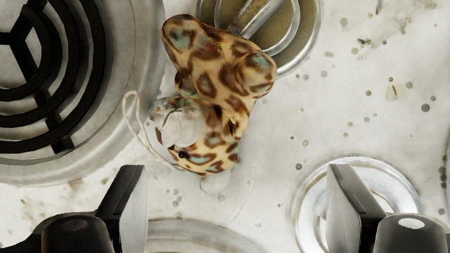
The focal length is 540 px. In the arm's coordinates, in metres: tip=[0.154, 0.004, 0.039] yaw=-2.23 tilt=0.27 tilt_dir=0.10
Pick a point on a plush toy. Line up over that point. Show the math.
Plush toy: pixel (238, 76)
Spot straight below the gripper: (269, 162)
Gap right in the picture ≈ -0.008 m
Gap up in the picture ≈ 0.036 m
Picture right, in the arm's axes = (cos(yaw), sin(yaw)) = (cos(-2.23), sin(-2.23)) = (-0.612, -0.790)
Picture up, in the arm's axes = (-sin(yaw), cos(yaw)) = (0.790, -0.612)
Move = gap right · picture right + gap up · picture up = -0.008 · (-0.612, -0.790) + 0.036 · (0.790, -0.612) = (0.033, -0.016) m
Goal = tip + move = (0.154, 0.004) + (0.033, -0.016) = (0.187, -0.012) m
Distance to move = √(0.033² + (-0.016)²) = 0.037 m
Lined up to begin with (within 0.02 m)? 0.037 ≥ 0.02, so no
